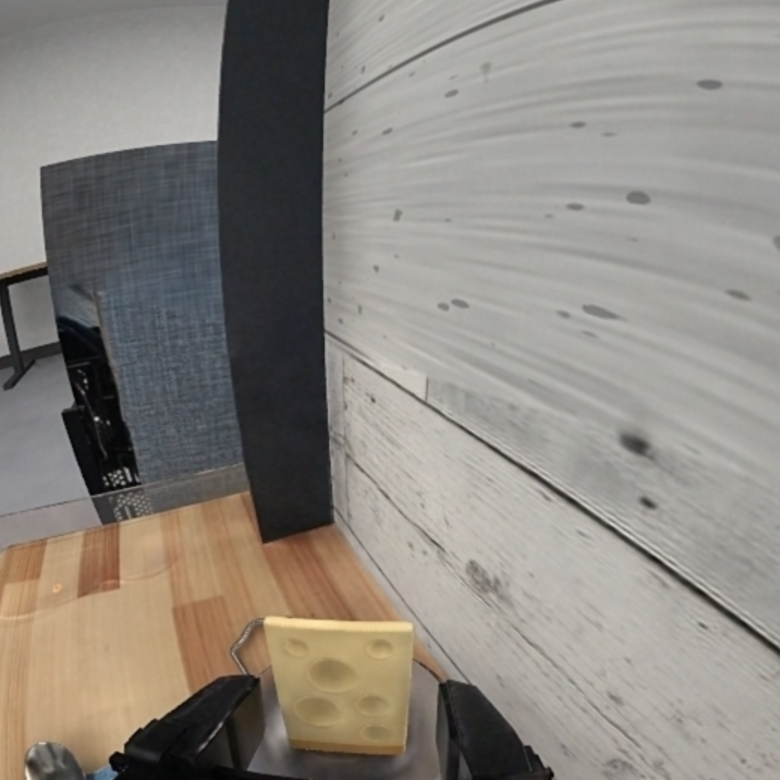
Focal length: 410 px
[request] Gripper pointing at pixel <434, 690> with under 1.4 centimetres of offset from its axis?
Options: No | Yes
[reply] No
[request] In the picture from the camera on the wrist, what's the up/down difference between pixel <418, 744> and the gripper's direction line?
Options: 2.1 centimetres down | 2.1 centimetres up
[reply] 2.1 centimetres down
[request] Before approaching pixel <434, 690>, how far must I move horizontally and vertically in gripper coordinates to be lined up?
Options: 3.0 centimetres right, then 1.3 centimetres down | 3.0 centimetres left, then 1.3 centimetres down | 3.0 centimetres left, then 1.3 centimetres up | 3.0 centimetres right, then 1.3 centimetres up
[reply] 3.0 centimetres right, then 1.3 centimetres down
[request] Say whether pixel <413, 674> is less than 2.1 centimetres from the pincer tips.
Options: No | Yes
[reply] No
